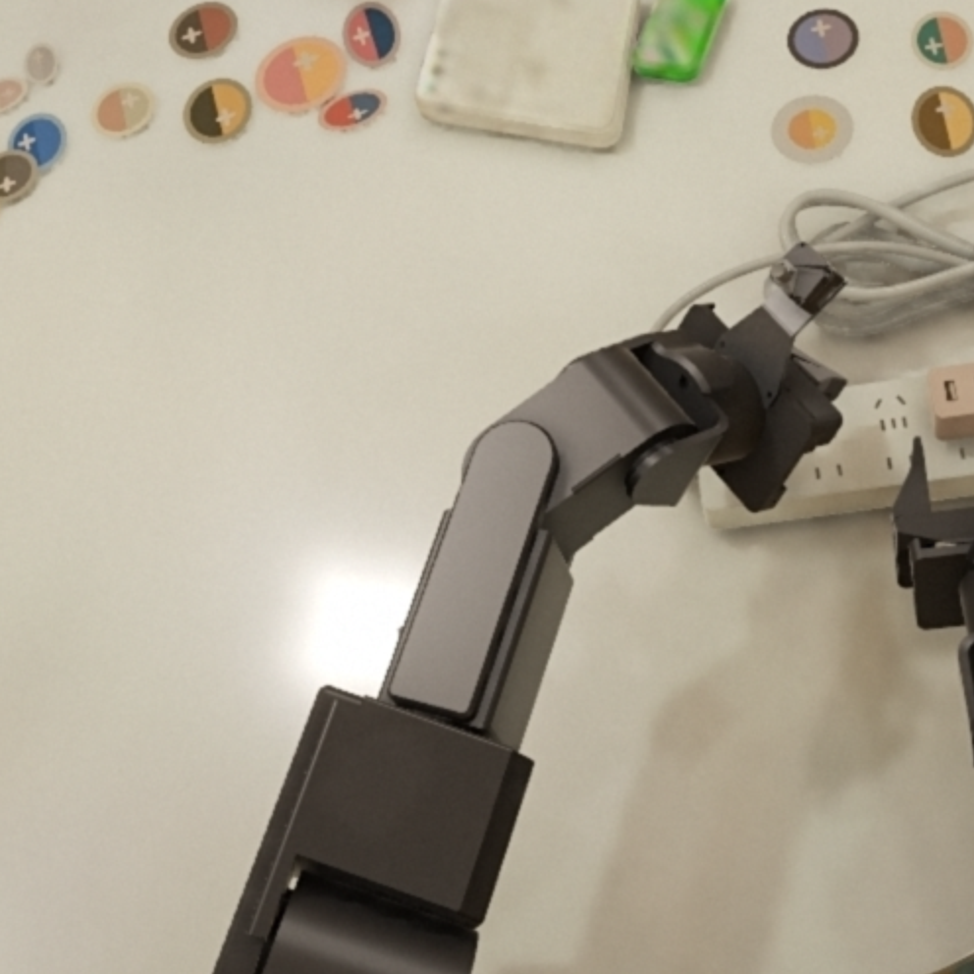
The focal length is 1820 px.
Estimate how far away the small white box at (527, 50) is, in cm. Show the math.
Actual size: about 14.8 cm
Opposite edges: (430, 35), (631, 68)
Apparent size = sqrt((631 - 430)^2 + (68 - 35)^2) = 204 px
Distance = focal length * actual size / apparent size = 1820 * 14.8 / 204 = 132.0 cm
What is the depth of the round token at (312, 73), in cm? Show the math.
Actual size: about 6.9 cm
Opposite edges: (255, 73), (345, 73)
Apparent size = 345 - 255 = 90 px
Distance = focal length * actual size / apparent size = 1820 * 6.9 / 90 = 139.5 cm
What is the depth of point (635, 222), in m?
1.196
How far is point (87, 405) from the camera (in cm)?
121.5
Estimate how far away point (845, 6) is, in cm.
124.7
